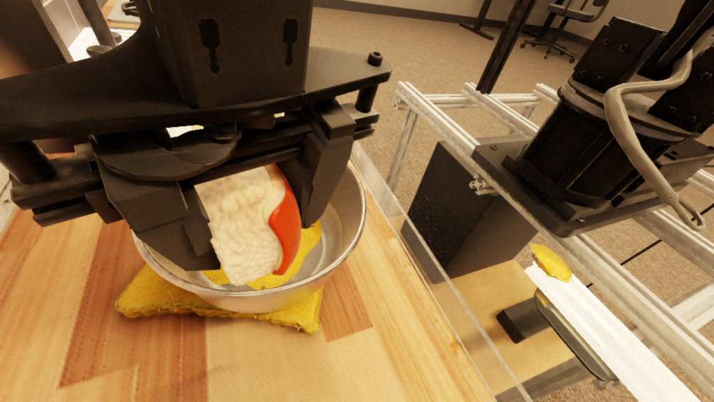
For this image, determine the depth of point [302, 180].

Approx. 99 mm.

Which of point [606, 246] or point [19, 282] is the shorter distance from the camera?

Point [19, 282].

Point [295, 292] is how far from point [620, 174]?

Approx. 270 mm.

